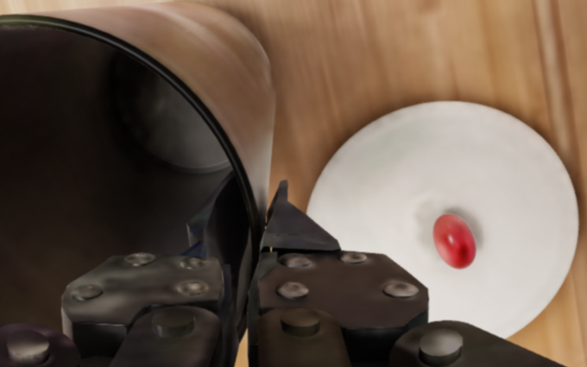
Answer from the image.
Estimate depth: the surface at column 186, row 332. Give it in cm. 10.1 centimetres.
Is the surface at column 558, row 168 more distant from the camera than 50 centimetres? Write 1 for yes and 0 for no. 0
What distance separates the surface at column 522, row 43 from the camera, in cm? 30.5 centimetres.
Report the depth value at the surface at column 360, row 164. Give it in cm. 31.4 centimetres.
If I'm looking through this camera, how far away is the surface at column 23, row 178, in cm? 23.4 centimetres.
What's the as-the-crow-flies distance from the surface at column 360, row 164 to the surface at column 522, row 43, in cm? 8.0 centimetres.
Which is the closer of the two, the surface at column 188, row 333 or the surface at column 80, row 247? The surface at column 188, row 333.
